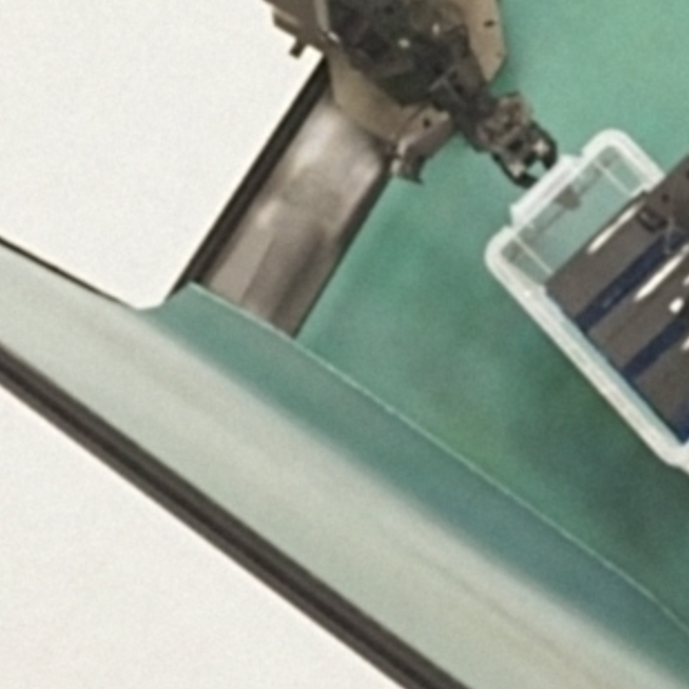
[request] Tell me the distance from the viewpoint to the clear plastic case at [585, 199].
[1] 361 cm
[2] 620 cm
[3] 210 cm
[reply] [3] 210 cm
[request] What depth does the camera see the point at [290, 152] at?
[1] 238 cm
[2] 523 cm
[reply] [1] 238 cm
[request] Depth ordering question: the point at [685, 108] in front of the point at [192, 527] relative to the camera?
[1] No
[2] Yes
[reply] [1] No
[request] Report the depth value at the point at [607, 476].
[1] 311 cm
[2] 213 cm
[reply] [2] 213 cm
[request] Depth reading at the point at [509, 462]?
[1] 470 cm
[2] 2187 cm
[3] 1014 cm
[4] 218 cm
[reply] [4] 218 cm
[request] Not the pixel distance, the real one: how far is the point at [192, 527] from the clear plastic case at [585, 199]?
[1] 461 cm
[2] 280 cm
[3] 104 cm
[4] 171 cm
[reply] [3] 104 cm
